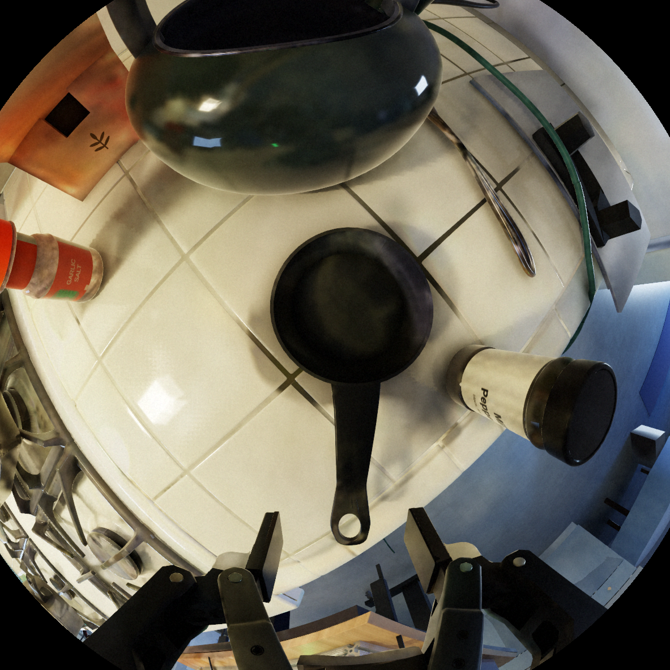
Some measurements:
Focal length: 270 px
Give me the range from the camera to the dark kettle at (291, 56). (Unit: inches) The camera is separated from the dark kettle at (291, 56) by 2.6 inches.
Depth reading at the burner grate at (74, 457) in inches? The estimated depth of the burner grate at (74, 457) from the camera is 6.1 inches.
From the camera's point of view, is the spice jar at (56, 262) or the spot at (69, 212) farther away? Out of the spot at (69, 212) and the spice jar at (56, 262), the one further from the camera is the spot at (69, 212).
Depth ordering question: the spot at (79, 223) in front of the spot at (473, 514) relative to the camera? yes
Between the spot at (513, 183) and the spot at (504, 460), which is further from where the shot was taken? Of the pair the spot at (504, 460) and the spot at (513, 183), the one farther out is the spot at (504, 460).
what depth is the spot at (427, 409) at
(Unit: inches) The distance from the camera to the spot at (427, 409) is 6.9 inches.
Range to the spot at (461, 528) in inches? The range from the camera to the spot at (461, 528) is 46.9 inches.
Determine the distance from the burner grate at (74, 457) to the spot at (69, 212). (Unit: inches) In the real scene, the burner grate at (74, 457) and the spot at (69, 212) are separated by 9.2 inches, point to point.
